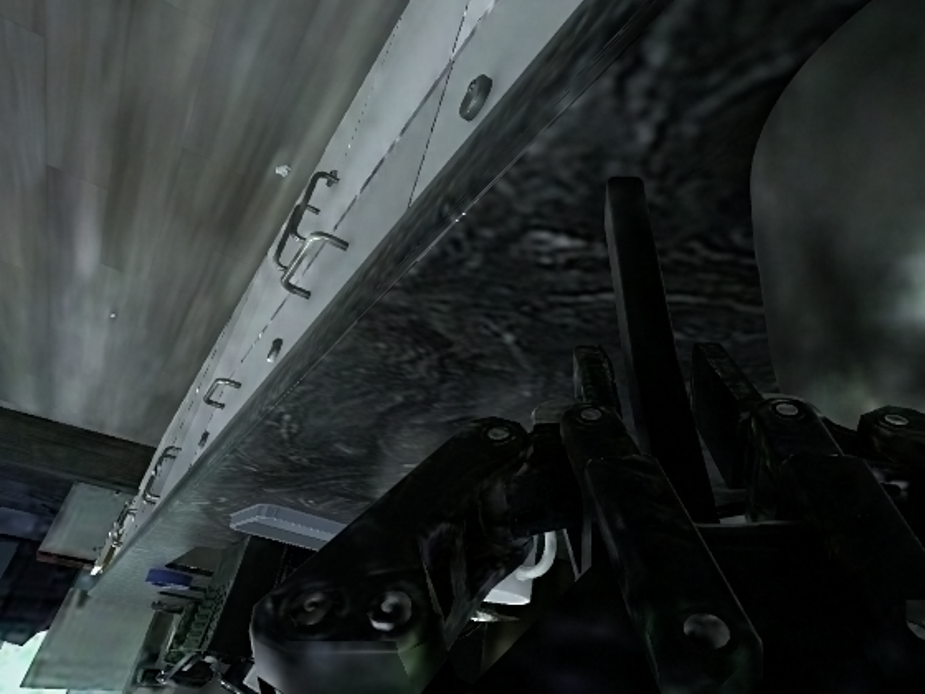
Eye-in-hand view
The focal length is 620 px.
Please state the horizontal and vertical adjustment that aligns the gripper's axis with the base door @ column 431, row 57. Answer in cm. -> It's 11 centimeters left and 10 centimeters up.
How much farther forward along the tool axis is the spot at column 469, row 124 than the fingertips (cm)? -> The spot at column 469, row 124 is 18 centimeters ahead.
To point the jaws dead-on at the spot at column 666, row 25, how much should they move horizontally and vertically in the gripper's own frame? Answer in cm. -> It's 1 centimeter right and 9 centimeters up.
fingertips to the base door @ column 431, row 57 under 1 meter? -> yes
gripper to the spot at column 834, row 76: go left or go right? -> The answer is right.
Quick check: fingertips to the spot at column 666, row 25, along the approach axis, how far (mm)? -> Approximately 36 millimeters.
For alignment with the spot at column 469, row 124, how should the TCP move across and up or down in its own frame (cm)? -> Shift 6 centimeters left and 6 centimeters up.
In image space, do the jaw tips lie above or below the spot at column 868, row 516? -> The jaw tips appear above the spot at column 868, row 516 in the photo.
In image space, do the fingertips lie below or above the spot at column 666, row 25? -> The fingertips appear below the spot at column 666, row 25 in the photo.
